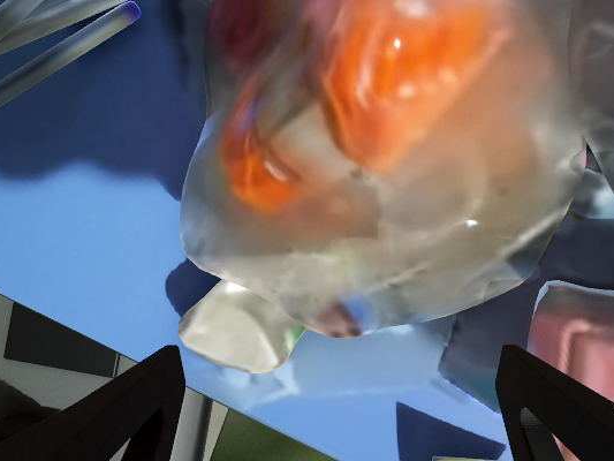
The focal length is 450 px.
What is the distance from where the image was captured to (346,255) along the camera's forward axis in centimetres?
17.5

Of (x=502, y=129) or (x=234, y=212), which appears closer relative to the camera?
(x=502, y=129)

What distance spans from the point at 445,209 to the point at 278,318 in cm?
9.7

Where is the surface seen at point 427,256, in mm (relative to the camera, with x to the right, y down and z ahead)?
(44, 9, 162)

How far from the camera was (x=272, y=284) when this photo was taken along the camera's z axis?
0.19 m

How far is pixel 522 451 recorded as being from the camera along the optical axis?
9.6cm

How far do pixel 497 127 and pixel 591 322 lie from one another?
8.4cm

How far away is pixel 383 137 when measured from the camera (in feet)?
0.41

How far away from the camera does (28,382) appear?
0.80 metres

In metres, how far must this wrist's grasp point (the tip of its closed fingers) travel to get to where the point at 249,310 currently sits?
0.10

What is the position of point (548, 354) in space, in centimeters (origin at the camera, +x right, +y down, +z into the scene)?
(9.1, 4.7, 16.6)

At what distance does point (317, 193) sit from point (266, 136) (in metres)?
0.03

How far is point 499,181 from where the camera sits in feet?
0.52

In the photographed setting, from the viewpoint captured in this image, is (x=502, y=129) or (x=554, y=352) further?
(x=554, y=352)

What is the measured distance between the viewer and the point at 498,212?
0.16 meters

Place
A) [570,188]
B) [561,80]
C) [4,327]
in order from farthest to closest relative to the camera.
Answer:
1. [4,327]
2. [570,188]
3. [561,80]

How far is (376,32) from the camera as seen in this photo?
0.10 metres

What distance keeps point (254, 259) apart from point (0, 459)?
0.386 feet

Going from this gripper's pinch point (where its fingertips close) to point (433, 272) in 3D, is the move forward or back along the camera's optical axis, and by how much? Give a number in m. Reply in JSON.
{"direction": "forward", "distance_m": 0.057}

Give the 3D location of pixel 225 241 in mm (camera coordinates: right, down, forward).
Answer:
(-31, 4, 173)

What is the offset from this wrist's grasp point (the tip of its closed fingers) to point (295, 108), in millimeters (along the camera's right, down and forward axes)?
(-12, -70, 22)

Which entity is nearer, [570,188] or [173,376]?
[173,376]

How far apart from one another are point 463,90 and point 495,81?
1.1cm

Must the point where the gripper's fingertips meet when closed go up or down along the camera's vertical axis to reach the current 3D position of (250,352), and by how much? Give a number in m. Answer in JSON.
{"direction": "down", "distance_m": 0.025}

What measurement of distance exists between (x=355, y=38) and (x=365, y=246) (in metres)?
0.08

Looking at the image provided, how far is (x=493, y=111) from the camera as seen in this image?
13.3cm

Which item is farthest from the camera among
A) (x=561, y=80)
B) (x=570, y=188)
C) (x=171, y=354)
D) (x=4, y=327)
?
(x=4, y=327)
